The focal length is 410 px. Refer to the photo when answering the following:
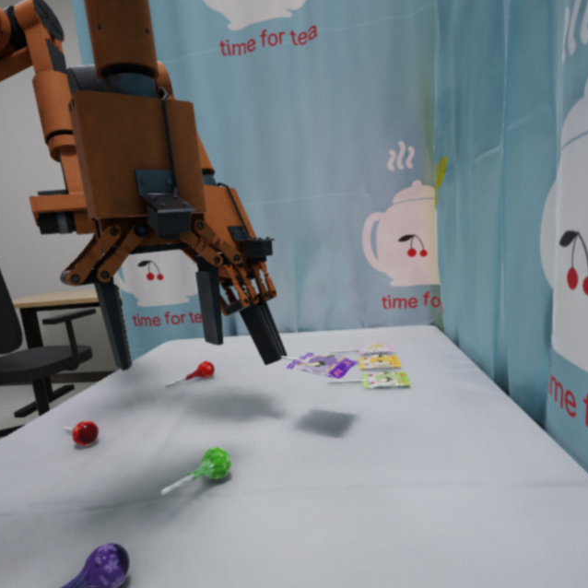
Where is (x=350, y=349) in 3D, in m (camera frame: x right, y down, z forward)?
(0.098, 0.098, 0.709)

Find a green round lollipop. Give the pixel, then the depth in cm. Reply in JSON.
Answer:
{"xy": [214, 462], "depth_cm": 34.1}

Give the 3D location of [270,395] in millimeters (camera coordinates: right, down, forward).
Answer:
(-31, 136, 537)

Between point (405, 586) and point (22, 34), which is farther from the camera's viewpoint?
point (22, 34)

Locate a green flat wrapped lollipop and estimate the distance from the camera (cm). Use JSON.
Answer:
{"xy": [382, 379], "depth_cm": 54.1}

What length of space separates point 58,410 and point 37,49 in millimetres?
626

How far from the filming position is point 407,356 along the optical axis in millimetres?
657

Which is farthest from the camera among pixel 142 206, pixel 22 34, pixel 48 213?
pixel 22 34

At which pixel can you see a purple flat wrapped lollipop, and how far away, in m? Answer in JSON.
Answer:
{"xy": [309, 363], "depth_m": 0.426}

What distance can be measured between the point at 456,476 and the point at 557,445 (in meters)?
0.107

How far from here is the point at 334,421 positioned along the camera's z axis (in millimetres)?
445

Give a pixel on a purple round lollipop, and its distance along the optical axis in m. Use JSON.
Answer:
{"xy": [106, 579], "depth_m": 0.228}

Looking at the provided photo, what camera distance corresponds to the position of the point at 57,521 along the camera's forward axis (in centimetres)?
30.9

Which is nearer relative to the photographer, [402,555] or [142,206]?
[402,555]

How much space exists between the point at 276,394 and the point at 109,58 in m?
0.402

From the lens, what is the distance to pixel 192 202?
0.318 metres

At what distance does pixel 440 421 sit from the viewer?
16.70 inches

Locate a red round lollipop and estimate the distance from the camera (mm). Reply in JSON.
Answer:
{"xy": [87, 434], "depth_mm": 428}

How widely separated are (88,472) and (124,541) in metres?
0.125

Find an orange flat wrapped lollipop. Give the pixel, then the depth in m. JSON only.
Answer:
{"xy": [369, 360], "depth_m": 0.632}

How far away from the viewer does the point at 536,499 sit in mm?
292

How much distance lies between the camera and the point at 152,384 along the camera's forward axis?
0.625 metres

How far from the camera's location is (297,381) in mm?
585
